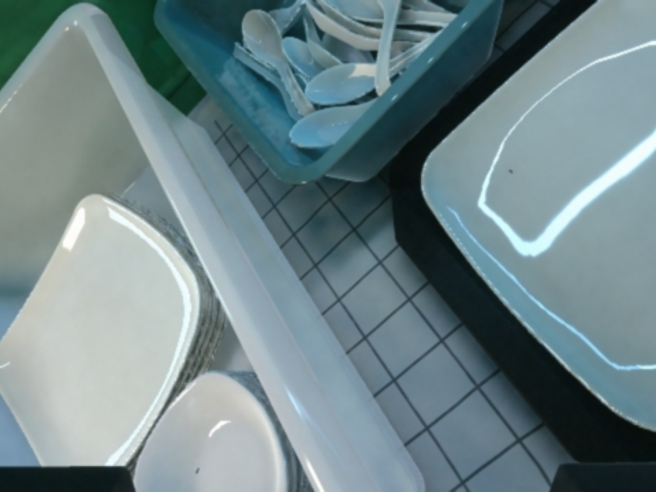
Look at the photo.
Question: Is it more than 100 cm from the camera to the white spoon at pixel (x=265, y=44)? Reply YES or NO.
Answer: NO

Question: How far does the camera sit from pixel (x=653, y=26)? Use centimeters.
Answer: 27.2 cm from the camera.

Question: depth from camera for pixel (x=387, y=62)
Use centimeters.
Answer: Roughly 32.0 cm.

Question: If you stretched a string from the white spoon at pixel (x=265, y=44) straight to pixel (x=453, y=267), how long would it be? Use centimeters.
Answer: About 31.5 cm, straight-line.

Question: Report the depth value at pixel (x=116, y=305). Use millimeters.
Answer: Approximately 422 mm.

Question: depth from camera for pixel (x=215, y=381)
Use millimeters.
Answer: Pixel (x=215, y=381) sits about 308 mm away.

